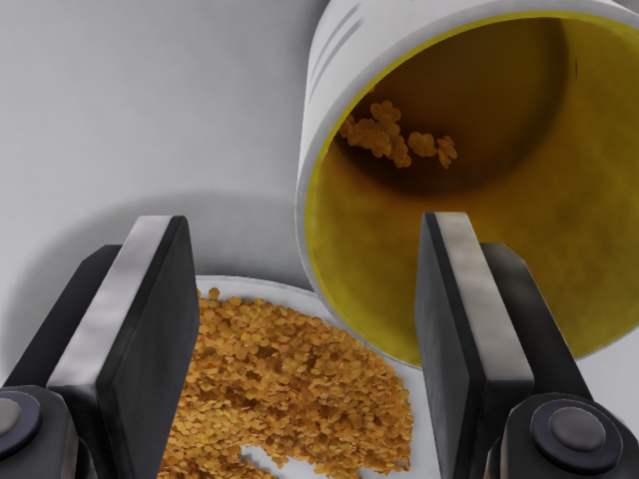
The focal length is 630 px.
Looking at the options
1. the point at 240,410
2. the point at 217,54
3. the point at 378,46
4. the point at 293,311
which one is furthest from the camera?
the point at 240,410

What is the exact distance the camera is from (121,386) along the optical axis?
0.214 ft

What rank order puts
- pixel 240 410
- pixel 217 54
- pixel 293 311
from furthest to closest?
pixel 240 410
pixel 293 311
pixel 217 54

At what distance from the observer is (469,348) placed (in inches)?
2.62

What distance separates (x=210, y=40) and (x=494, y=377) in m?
0.163

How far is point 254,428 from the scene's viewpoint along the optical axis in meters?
0.276

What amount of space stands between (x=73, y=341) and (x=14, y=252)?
0.193 m

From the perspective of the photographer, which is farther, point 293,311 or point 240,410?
point 240,410

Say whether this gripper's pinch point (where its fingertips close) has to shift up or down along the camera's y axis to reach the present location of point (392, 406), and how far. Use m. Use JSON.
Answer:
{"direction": "down", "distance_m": 0.067}

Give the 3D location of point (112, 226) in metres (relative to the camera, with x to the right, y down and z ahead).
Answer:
(-0.076, -0.005, 0.233)

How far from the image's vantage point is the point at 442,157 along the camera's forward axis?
198mm

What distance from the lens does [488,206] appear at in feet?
0.653

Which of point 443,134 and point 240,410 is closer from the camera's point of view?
point 443,134

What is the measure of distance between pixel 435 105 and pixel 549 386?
0.147 meters

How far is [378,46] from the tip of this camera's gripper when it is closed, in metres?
0.041

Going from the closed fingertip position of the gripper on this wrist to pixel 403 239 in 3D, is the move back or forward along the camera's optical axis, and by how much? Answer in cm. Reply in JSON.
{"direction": "forward", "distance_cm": 8.4}

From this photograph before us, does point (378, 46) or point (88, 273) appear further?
point (378, 46)

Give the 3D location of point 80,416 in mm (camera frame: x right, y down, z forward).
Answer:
(-24, 18, 65)

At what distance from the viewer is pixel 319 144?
0.371ft

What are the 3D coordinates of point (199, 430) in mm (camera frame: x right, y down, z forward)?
(-53, 85, 281)

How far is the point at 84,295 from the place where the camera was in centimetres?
8.1

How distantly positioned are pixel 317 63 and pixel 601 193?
8.0 centimetres

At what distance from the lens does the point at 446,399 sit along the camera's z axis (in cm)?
7.4

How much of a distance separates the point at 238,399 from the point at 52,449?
215 millimetres

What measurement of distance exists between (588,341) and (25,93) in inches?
7.24

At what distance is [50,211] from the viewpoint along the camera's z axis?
0.230m

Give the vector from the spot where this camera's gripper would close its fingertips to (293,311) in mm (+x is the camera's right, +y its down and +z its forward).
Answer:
(-8, 23, 135)
